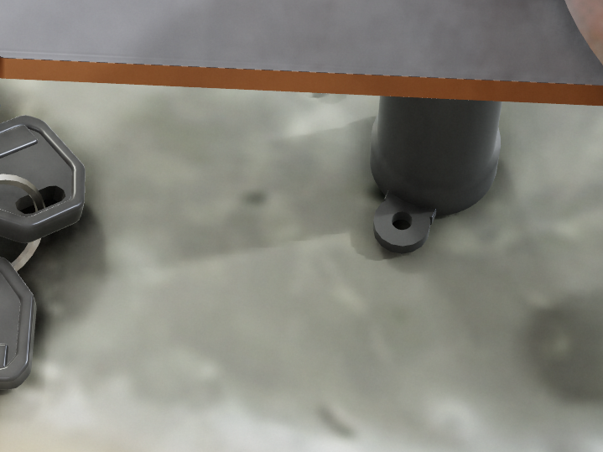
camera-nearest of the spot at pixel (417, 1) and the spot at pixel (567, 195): The spot at pixel (417, 1).
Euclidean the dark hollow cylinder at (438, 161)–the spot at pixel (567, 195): 0.032 m.
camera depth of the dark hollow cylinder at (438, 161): 0.376 m.
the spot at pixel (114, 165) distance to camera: 0.397 m.
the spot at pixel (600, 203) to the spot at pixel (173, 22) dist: 0.201 m.
